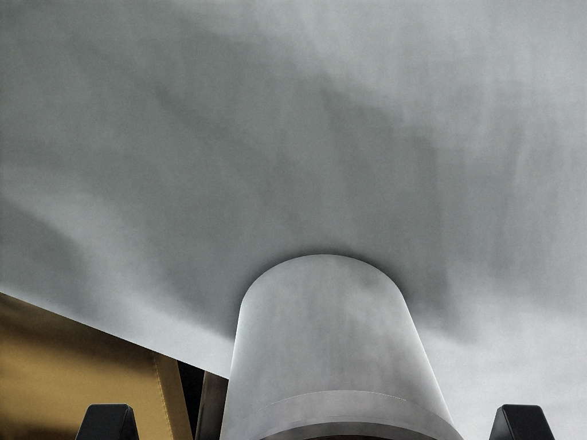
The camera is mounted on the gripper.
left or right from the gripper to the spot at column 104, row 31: Left
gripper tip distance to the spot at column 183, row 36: 73 millimeters
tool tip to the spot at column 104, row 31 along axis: 23 millimeters
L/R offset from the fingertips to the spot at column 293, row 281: 3 millimeters left
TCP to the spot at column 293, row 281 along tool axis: 14 millimeters
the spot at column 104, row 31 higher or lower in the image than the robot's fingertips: Higher
